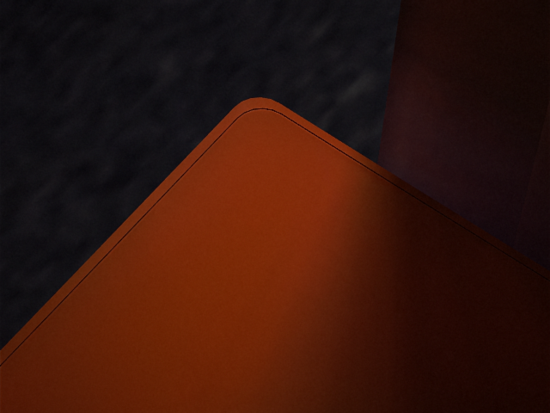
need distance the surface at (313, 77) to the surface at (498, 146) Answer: ~0.9 meters
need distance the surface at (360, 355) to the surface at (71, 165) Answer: ~0.9 meters
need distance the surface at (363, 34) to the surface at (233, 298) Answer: ~0.9 meters
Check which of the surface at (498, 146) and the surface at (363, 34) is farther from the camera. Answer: the surface at (363, 34)
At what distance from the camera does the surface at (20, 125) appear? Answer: ~1.4 meters
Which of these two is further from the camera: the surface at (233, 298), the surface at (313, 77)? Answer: the surface at (313, 77)
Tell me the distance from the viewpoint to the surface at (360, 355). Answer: ~0.6 meters
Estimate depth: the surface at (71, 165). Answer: ~1.4 meters
